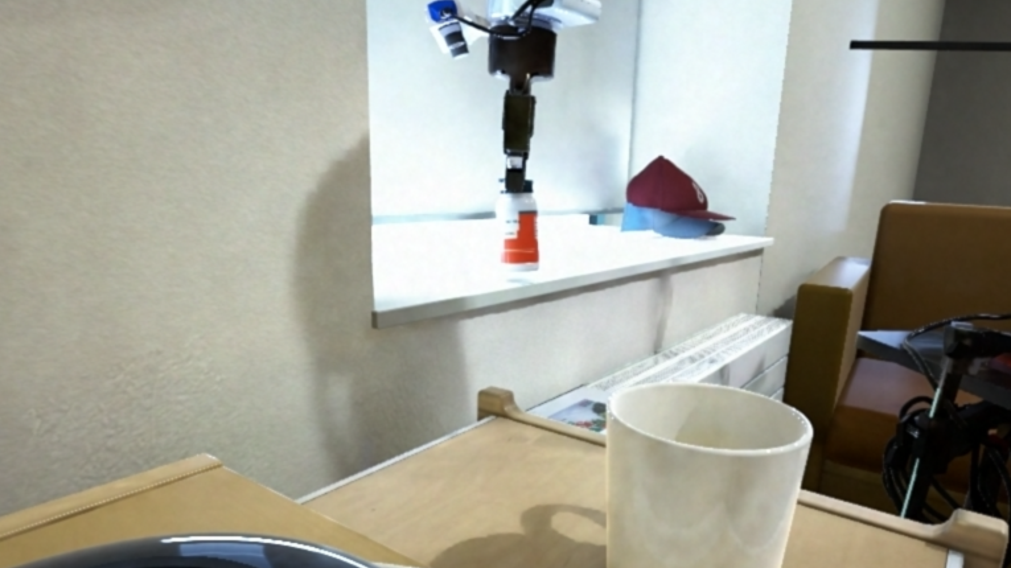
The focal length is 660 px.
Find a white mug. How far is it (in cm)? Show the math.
Position in the image: (668, 490)
Edge pixels: (606, 486), (789, 529)
Size in pixels = √((789 - 606)² + (529 - 486)²) = 188 px
Actual size ≈ 8.1 cm
Distance from the camera = focal length × actual size / size in pixels = 660 × 8.1 / 188 = 28.4 cm
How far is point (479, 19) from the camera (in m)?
0.721
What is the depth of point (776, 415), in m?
0.324
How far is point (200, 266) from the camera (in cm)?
45.9
